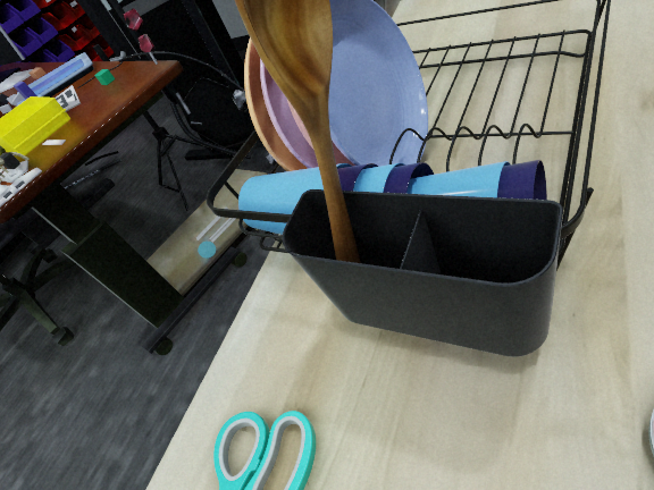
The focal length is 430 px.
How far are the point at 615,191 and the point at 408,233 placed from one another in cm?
20.9

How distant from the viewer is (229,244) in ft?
5.645

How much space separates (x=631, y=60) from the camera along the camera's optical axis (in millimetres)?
457

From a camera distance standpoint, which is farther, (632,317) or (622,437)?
(632,317)

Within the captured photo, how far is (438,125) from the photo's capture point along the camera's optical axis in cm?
49.8

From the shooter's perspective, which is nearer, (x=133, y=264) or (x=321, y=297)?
(x=321, y=297)

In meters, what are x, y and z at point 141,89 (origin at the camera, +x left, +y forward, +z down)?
(0.527, 1.228, -0.444)

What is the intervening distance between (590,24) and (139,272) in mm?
1373

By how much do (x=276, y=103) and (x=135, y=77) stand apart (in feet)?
3.697

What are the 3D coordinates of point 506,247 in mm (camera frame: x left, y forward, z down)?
(-106, 252, 2)

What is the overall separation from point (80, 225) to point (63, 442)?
0.775 m

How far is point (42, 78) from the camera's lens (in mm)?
1599

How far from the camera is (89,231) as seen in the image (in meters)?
1.301

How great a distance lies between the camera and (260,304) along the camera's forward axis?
41.2 centimetres

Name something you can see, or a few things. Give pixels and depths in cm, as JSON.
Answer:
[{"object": "brown wooden spoon", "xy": [294, 41], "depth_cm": 21.9}, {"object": "black utensil holder", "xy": [426, 293], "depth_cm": 23.1}, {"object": "teal scissors", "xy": [258, 472], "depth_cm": 29.8}, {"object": "black wire rack", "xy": [572, 225], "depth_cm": 24.0}]

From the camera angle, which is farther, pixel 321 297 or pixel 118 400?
pixel 118 400

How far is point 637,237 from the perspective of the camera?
326 mm

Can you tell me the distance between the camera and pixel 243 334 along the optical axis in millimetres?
396
